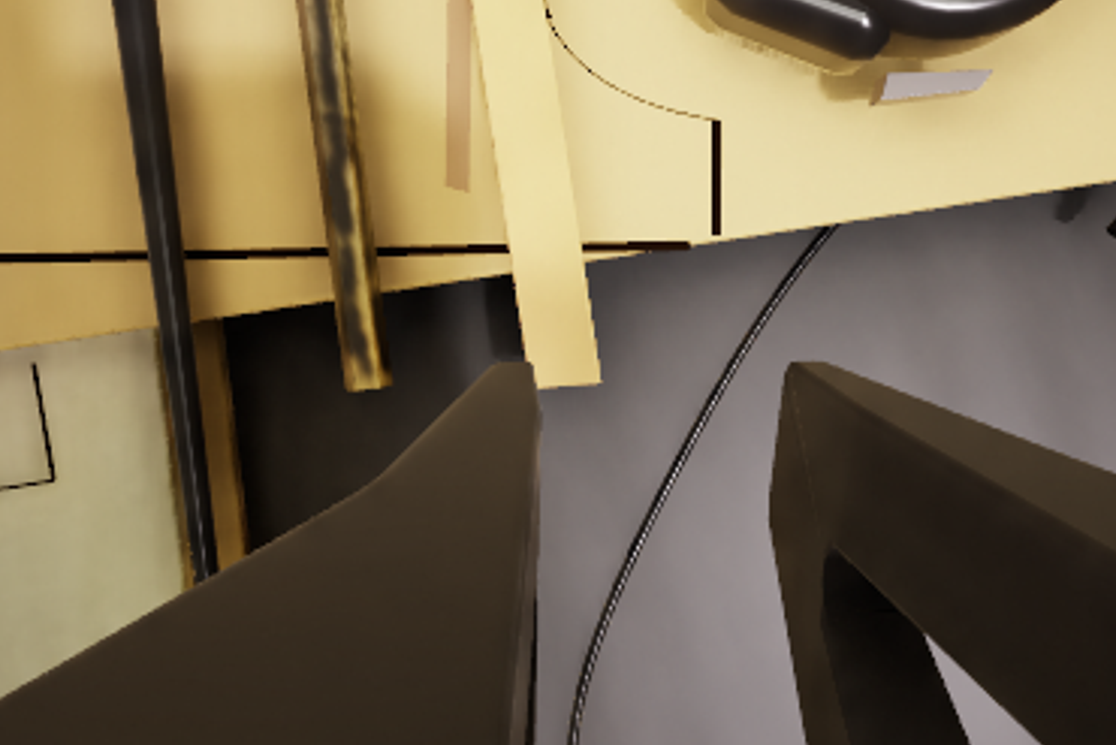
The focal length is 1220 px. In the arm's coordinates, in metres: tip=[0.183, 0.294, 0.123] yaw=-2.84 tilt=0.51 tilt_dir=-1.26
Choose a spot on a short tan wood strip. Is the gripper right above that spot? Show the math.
Short tan wood strip: at (559, 318)
Spot straight below the gripper: (577, 378)
Offset right in the image: about -0.003 m
Offset up in the image: about 0.009 m
Image right, in the arm's axes = (cos(yaw), sin(yaw)) = (cos(-2.84), sin(-2.84)) = (-0.955, -0.297)
Image up, in the arm's axes = (-sin(yaw), cos(yaw)) = (0.297, -0.955)
Move = offset right * image right + offset up * image up = -0.003 * (-0.955, -0.297) + 0.009 * (0.297, -0.955) = (0.006, -0.008) m
Target = tip + move = (0.183, 0.294) + (0.006, -0.008) = (0.189, 0.286) m
Distance to move = sqrt(0.006^2 + (-0.008)^2) = 0.010 m
Lined up (within 0.02 m)? 0.010 < 0.02, so yes
